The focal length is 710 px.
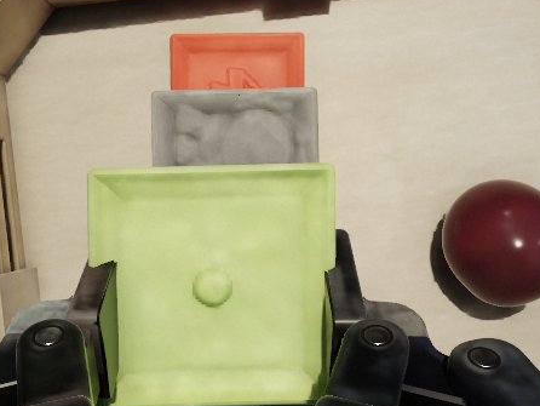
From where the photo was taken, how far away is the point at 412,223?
13.04 inches

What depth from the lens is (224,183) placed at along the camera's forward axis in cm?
15.4

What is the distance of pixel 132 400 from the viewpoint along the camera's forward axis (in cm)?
15.5

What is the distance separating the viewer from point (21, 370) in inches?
4.76

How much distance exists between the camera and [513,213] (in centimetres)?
28.8

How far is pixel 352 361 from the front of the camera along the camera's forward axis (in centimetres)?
12.4

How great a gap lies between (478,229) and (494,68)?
0.087m

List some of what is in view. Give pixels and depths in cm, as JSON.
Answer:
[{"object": "dark red toy plum", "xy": [487, 246], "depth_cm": 28.7}, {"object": "yellow-green toy block", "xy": [201, 290], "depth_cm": 15.5}]

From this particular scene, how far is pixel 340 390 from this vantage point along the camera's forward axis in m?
0.118

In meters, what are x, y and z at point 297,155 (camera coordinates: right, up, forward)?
(0.009, 0.015, 0.227)

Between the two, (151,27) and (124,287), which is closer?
(124,287)

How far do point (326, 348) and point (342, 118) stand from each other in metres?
0.192

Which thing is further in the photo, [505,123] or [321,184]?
[505,123]

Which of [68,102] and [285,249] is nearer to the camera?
[285,249]

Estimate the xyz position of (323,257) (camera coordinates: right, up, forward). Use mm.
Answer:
(12, -12, 154)

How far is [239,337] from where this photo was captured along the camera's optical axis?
0.158 m

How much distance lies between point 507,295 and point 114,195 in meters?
0.195

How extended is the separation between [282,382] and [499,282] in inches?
6.31
